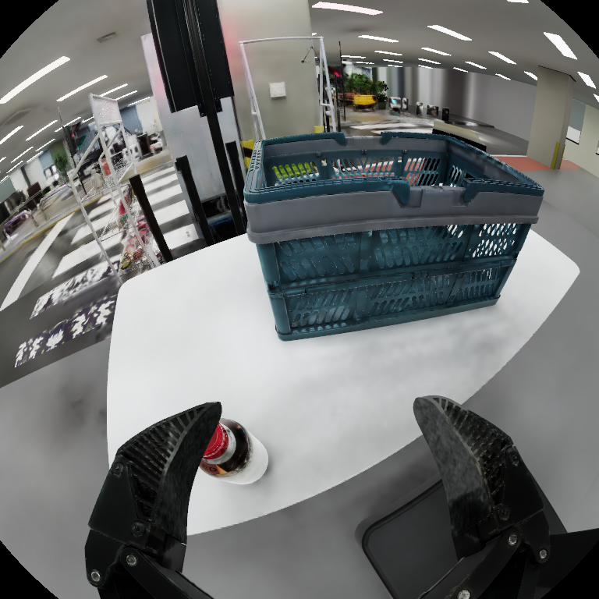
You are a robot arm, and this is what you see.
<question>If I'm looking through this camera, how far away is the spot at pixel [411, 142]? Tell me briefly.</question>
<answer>The spot at pixel [411, 142] has a depth from the camera of 0.462 m.</answer>
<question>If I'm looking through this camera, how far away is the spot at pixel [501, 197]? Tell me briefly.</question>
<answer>The spot at pixel [501, 197] has a depth from the camera of 0.258 m.</answer>
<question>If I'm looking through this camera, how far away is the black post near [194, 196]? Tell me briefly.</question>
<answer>The black post near [194, 196] has a depth from the camera of 1.441 m.</answer>
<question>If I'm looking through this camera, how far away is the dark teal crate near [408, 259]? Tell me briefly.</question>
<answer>The dark teal crate near [408, 259] has a depth from the camera of 0.532 m.</answer>
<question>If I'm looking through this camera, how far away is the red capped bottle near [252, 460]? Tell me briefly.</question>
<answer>The red capped bottle near [252, 460] has a depth from the camera of 0.229 m.</answer>
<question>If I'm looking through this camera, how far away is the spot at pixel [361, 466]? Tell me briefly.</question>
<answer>The spot at pixel [361, 466] has a depth from the camera of 0.277 m.</answer>
